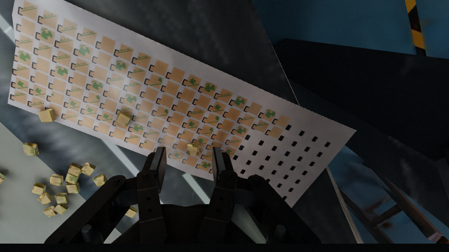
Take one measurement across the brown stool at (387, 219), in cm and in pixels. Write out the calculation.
Physical span ≈ 21.1 cm
Endpoints: (372, 235), (409, 199)
Span in pixels = √((409 − 372)² + (235 − 199)²) = 52 px
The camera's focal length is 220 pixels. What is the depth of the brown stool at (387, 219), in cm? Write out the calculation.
Distance from the camera = focal length × physical span / span in pixels = 220 × 21.1 / 52 = 89.3 cm
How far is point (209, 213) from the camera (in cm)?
11.6
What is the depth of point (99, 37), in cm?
16.9
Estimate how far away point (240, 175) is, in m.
0.222
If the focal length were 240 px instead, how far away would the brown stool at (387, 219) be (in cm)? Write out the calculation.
Distance from the camera = focal length × physical span / span in pixels = 240 × 21.1 / 52 = 97.4 cm
